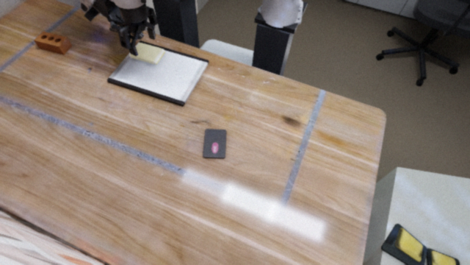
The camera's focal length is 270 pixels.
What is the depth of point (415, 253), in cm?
117.4
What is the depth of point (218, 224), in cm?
68.3
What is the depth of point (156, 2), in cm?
122.8
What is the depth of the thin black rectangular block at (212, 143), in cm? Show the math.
Physical size ≈ 6.4 cm
Opposite edges: (204, 143), (226, 144)
Apparent size = √((226 − 204)² + (144 − 143)²) = 22 px
Distance = focal length × physical size ÷ apparent size = 270 × 6.4 ÷ 22 = 78.5 cm
